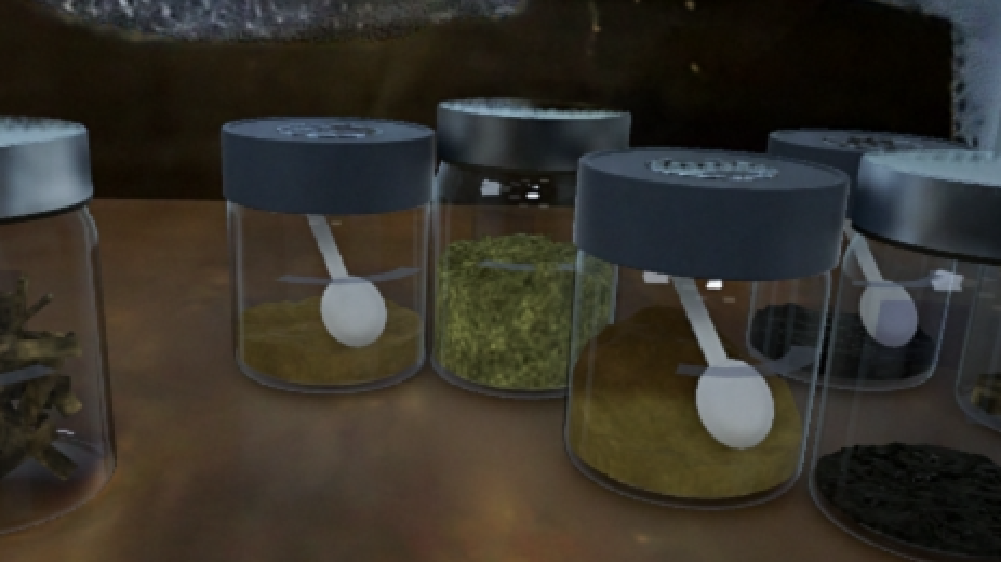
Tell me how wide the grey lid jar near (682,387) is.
~83 mm
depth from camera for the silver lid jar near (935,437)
~296 mm
